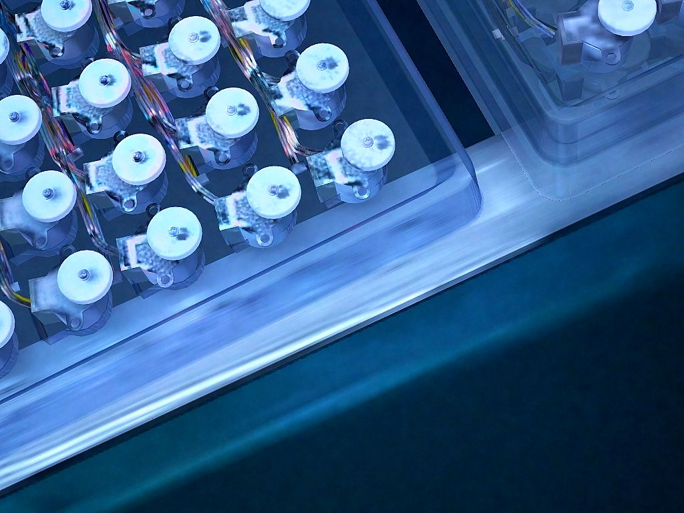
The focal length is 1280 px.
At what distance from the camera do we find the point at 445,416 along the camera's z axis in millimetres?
515

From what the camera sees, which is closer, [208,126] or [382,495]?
[382,495]

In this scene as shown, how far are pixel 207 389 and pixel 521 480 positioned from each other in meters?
0.13

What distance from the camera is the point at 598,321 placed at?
522 mm

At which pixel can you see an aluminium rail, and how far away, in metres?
(508, 210), 0.536 metres

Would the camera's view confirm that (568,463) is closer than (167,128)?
Yes

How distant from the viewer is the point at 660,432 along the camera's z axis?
1.653ft

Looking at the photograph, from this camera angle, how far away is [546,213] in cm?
53.4

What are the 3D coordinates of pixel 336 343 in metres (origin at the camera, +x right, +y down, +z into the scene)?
(-0.002, 0.036, 0.530)

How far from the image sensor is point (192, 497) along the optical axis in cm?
51.3

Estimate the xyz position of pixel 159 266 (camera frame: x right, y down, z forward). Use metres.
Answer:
(-0.074, 0.004, 0.518)

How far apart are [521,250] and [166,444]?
166 millimetres

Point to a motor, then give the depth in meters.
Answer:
(311, 73), 0.532 meters

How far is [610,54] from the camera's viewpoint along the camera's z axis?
0.50m

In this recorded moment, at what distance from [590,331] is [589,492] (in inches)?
2.58

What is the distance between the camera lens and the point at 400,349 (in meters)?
0.53

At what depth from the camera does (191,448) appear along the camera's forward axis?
0.52 meters

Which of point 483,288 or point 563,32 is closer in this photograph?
point 563,32

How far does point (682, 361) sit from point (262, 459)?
0.17 meters
